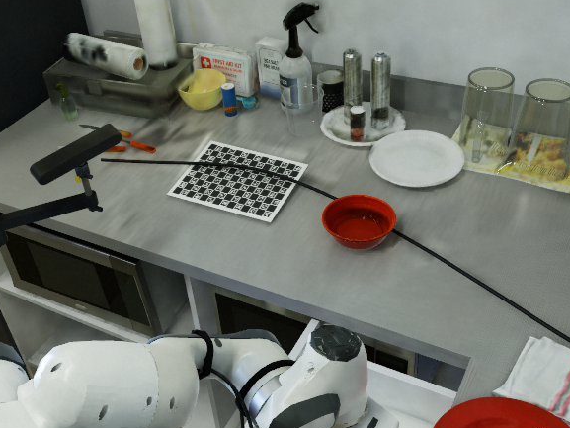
1. What's the depth of the grey rectangular container at (x=161, y=93) in this frame in feet? Return JSON.
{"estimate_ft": 6.4}
2. Depth-wise, which is further back, pixel (x=544, y=299) or pixel (x=346, y=58)? Return JSON.
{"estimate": "pixel (x=346, y=58)"}
3. What distance is there between the white plate at (x=410, y=159) and the grey rectangular container at (x=161, y=93) in feet? Return JSON.
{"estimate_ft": 2.4}
